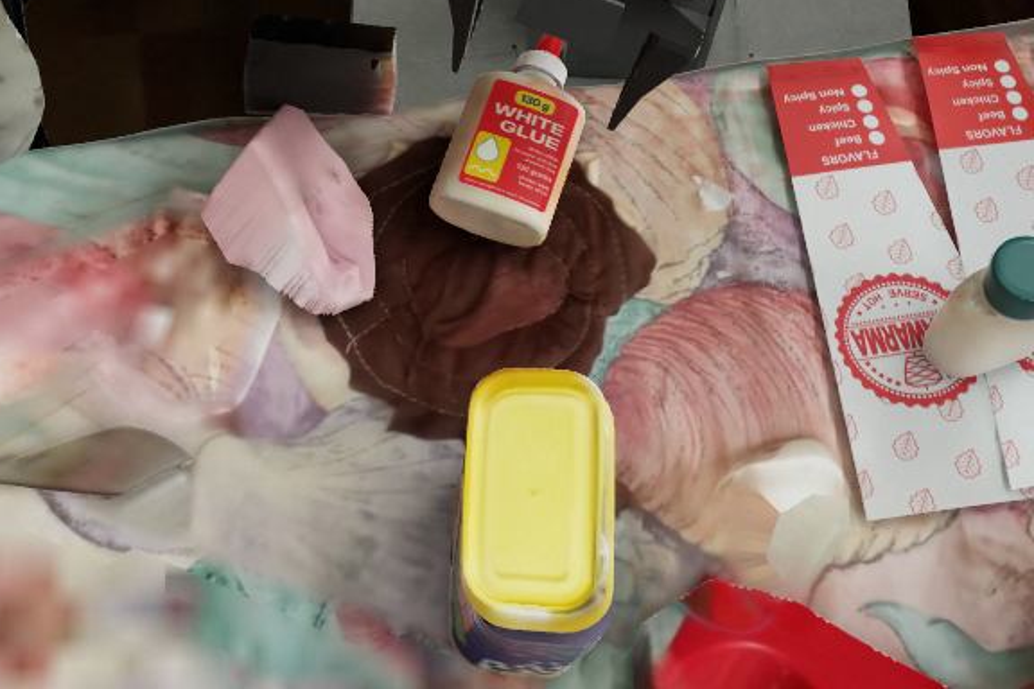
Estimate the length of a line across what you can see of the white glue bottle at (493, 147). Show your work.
Real size ≈ 6.2 cm
Edge pixels: (453, 134), (567, 173)
Apparent size = sqrt((567 - 453)^2 + (173 - 134)^2) = 120 px
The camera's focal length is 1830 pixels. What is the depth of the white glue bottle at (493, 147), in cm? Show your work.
Distance = focal length * real size / apparent size = 1830 * 6.2 / 120 = 94.5 cm
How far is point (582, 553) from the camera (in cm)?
79.1
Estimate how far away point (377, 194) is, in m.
0.977
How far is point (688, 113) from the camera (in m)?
1.010
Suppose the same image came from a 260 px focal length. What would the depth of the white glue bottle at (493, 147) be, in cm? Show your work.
Distance = focal length * real size / apparent size = 260 * 6.2 / 120 = 13.4 cm
